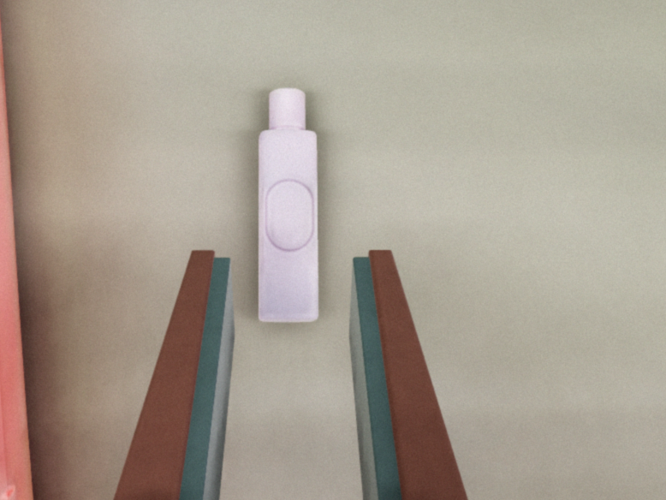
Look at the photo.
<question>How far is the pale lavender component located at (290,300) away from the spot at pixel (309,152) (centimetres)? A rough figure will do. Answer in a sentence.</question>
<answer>The pale lavender component located at (290,300) and the spot at pixel (309,152) sit about 4 cm from each other.</answer>
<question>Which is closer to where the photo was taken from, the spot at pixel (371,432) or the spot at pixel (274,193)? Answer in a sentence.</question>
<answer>Comparing the spot at pixel (371,432) with the spot at pixel (274,193), the nearer to the camera is the spot at pixel (371,432).</answer>
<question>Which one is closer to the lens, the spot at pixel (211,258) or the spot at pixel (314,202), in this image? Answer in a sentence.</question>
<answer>In this photo, of the spot at pixel (211,258) and the spot at pixel (314,202), the one closer to the camera is the spot at pixel (211,258).</answer>
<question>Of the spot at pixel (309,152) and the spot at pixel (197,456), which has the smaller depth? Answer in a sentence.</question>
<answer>Checking the spot at pixel (309,152) against the spot at pixel (197,456), the one with less depth is the spot at pixel (197,456).</answer>
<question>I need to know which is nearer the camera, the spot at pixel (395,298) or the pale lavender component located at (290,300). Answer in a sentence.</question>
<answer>Comparing the spot at pixel (395,298) with the pale lavender component located at (290,300), the nearer to the camera is the spot at pixel (395,298).</answer>
